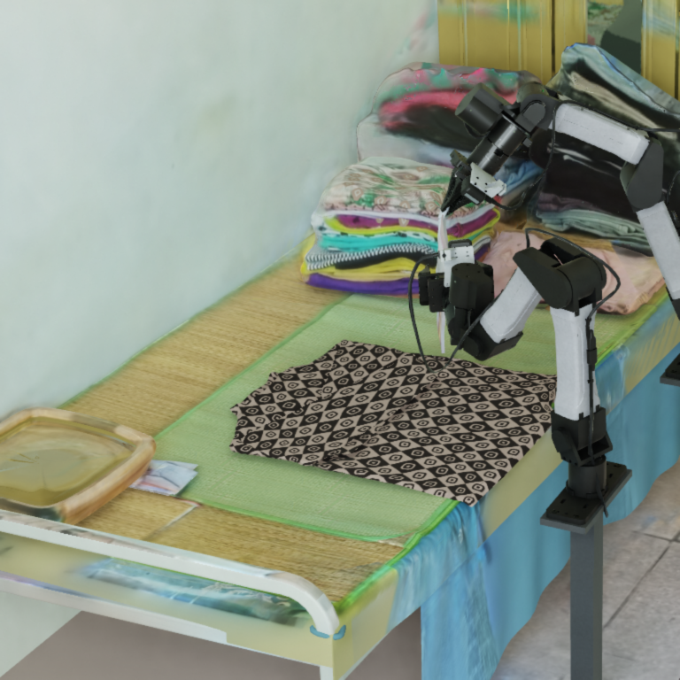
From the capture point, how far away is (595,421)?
3.25 metres

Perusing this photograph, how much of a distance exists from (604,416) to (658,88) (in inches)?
49.15

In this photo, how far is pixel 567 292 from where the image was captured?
312.6 centimetres

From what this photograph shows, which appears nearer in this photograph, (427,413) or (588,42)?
(427,413)

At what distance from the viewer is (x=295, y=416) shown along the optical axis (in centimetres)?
363.9

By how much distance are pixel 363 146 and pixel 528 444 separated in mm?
1171

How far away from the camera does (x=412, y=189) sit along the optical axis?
4.11 m

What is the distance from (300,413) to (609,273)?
816 millimetres

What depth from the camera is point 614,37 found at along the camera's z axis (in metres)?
4.51

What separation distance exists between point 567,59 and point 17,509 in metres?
1.71

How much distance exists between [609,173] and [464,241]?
3.078 ft

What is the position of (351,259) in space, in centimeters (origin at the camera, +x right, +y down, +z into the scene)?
(2.3, -16.6, 411.4)

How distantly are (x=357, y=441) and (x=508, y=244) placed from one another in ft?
2.79

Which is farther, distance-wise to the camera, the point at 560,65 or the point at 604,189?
the point at 560,65

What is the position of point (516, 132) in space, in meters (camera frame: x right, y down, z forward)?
(0.313, -0.368, 3.524)

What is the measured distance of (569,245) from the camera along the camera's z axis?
3.21m

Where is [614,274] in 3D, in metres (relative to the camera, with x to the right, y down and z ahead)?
(0.430, -0.102, 3.104)

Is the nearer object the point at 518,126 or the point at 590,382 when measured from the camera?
the point at 590,382

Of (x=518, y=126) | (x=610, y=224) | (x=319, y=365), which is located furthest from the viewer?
(x=610, y=224)

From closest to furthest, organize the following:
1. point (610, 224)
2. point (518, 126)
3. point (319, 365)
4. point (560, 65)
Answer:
point (518, 126) < point (319, 365) < point (610, 224) < point (560, 65)

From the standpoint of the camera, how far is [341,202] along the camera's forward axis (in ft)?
13.50

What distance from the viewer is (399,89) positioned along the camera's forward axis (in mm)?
4479

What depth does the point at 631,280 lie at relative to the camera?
13.341ft
